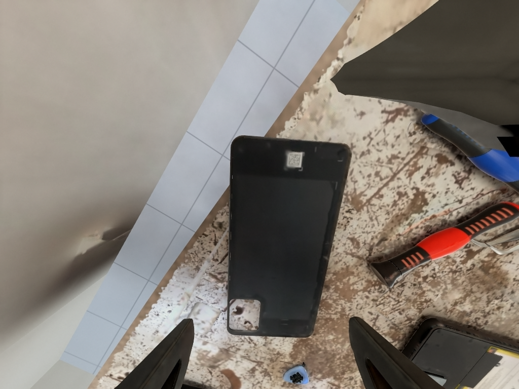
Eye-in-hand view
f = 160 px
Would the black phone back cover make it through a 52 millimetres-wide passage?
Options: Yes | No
No
